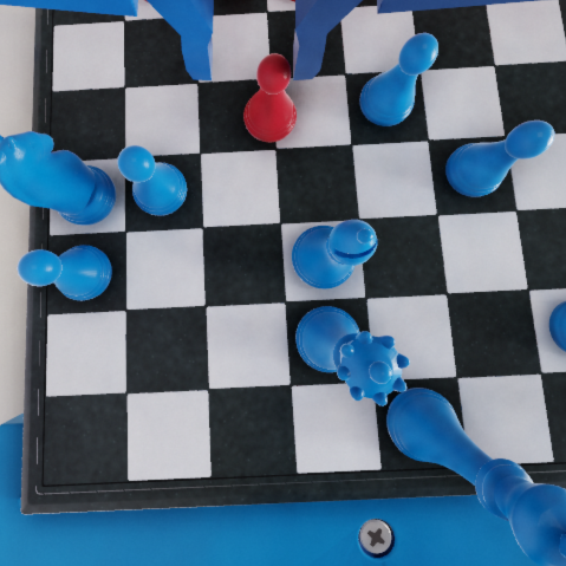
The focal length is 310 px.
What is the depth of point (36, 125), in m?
0.091
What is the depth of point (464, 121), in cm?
8.8
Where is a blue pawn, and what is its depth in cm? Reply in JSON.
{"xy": [477, 170], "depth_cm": 7.9}
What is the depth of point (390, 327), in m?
0.082
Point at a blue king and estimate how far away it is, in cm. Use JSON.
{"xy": [544, 528], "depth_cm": 4.2}
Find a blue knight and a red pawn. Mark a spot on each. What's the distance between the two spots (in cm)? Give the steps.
Blue knight: pixel (41, 174), depth ≈ 6.6 cm
Red pawn: pixel (264, 124), depth ≈ 8.3 cm
Offset in the image plane ≈ 5.1 cm
Depth offset = 8.3 - 6.6 = 1.7 cm
Straight-line distance = sqrt(offset in the image plane^2 + depth offset^2) = sqrt(5.1^2 + 1.7^2) = 5.4 cm
